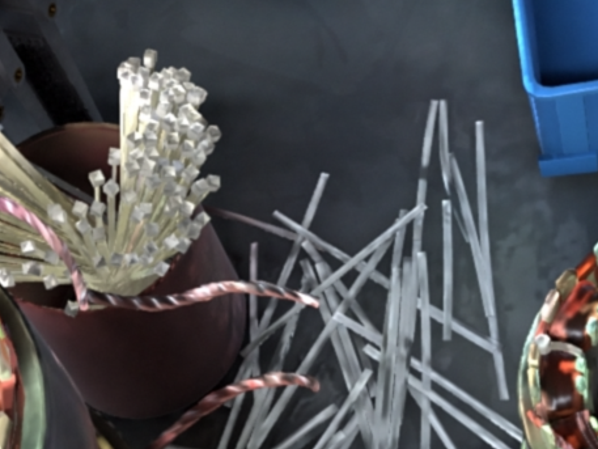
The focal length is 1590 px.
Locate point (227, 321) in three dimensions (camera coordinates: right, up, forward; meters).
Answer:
(-0.029, -0.039, 0.633)

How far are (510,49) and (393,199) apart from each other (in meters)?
0.09

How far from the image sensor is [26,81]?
64.2cm

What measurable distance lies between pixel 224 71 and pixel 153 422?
17.7cm

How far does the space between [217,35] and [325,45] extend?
0.05m

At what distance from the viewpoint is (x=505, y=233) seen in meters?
0.66

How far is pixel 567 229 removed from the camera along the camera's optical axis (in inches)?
25.86

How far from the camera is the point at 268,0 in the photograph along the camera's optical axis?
0.75m

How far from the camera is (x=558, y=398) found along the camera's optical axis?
19.68 inches

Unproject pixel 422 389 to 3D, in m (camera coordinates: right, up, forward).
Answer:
(0.048, -0.065, 0.629)

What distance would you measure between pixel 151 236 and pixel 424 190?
16.9cm

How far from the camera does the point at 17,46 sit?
657mm

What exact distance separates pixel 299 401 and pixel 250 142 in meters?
0.13

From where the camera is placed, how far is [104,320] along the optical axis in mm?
574

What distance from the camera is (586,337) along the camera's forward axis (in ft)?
1.67

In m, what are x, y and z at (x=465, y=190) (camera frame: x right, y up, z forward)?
(0.070, 0.014, 0.676)

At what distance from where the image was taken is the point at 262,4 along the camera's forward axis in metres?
0.75
